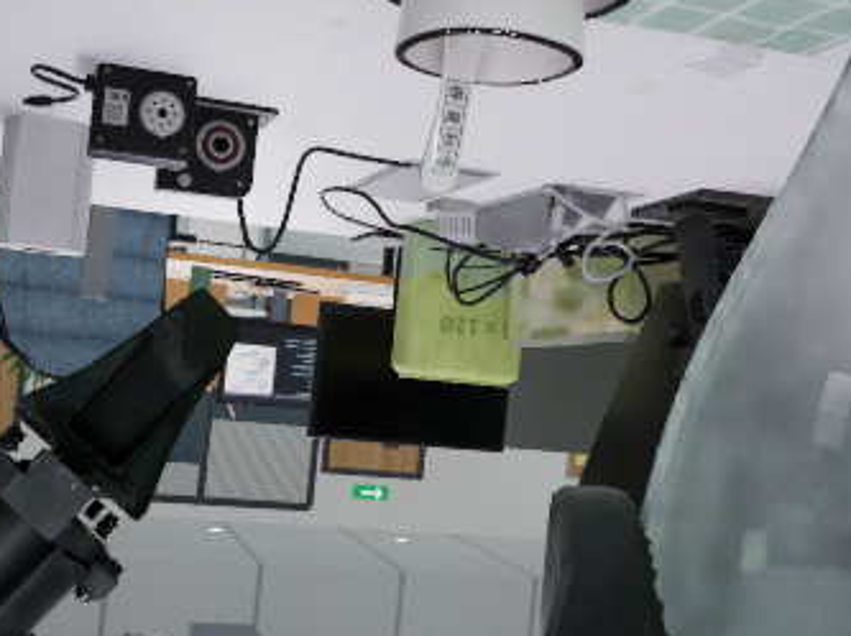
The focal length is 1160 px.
[request] For the white spoon near <456, 98>, what's the left/right correction for the gripper? Tell me briefly.
[reply] That's 1.7 centimeters left.
[request] What distance along the pointing axis separates the jaws from the white spoon near <456, 98>? Tell me briefly.
[reply] About 39.8 centimeters, forward only.
